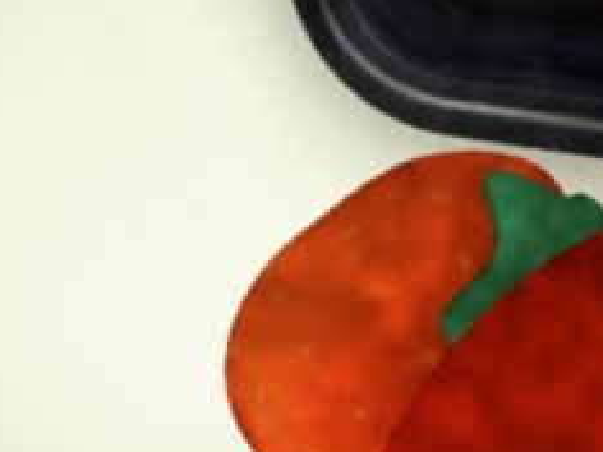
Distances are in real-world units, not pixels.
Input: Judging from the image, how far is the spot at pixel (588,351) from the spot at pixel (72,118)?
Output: Around 223 millimetres.
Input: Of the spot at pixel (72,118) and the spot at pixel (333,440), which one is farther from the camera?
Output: The spot at pixel (72,118) lies farther out.
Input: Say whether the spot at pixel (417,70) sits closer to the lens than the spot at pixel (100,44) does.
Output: yes
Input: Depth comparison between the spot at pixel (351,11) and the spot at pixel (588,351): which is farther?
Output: The spot at pixel (351,11), by depth.
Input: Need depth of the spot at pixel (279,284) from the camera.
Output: 190 millimetres, roughly.
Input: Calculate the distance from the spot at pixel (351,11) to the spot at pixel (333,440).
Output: Approximately 119 millimetres.
